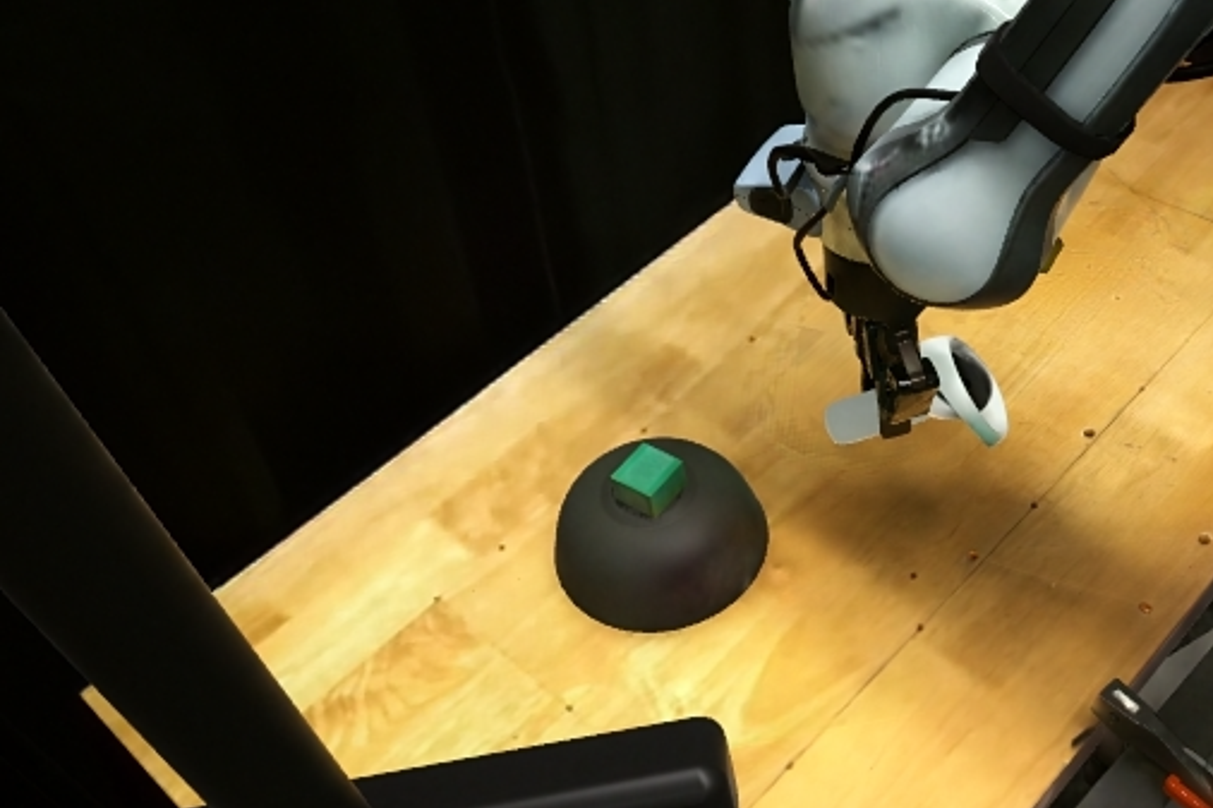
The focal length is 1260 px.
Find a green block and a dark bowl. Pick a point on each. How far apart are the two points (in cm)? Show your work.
Green block: at (636, 483), depth ~ 90.2 cm
Dark bowl: at (684, 569), depth ~ 90.6 cm
Difference in the image plane ~ 7.1 cm
Depth difference = 90.6 - 90.2 = 0.4 cm
Straight-line distance = sqrt(difference in the image plane**2 + depth difference**2) = sqrt(7.1**2 + 0.4**2) = 7.1 cm
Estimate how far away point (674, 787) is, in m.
0.30
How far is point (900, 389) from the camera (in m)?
0.78
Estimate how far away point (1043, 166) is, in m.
0.53
